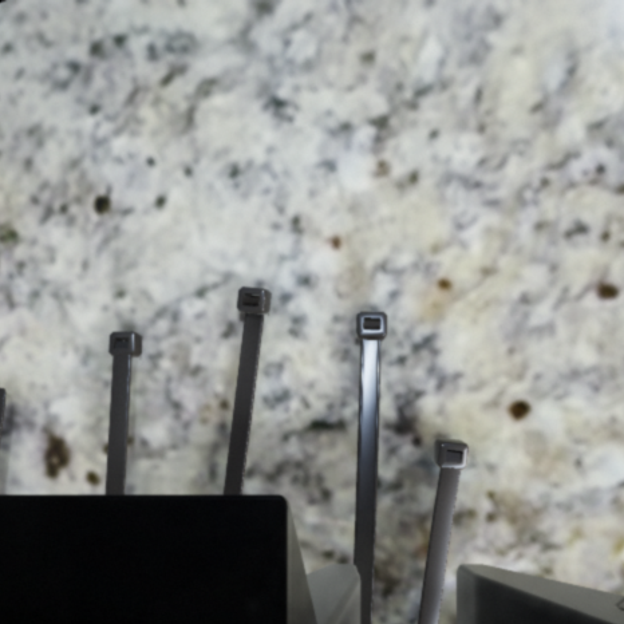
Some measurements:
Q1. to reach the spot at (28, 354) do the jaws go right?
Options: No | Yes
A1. No

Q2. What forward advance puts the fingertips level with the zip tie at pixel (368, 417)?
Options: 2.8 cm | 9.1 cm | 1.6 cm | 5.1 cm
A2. 5.1 cm

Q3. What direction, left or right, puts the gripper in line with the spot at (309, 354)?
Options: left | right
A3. left

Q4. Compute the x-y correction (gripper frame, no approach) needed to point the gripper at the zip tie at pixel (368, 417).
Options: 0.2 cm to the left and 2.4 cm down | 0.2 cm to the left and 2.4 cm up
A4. 0.2 cm to the left and 2.4 cm up

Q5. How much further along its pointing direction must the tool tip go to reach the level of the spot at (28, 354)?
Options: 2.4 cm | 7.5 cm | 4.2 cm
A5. 7.5 cm

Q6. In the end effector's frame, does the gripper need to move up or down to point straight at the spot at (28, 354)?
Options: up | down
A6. up

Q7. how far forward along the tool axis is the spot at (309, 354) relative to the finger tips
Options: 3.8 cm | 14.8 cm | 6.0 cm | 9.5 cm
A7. 6.0 cm

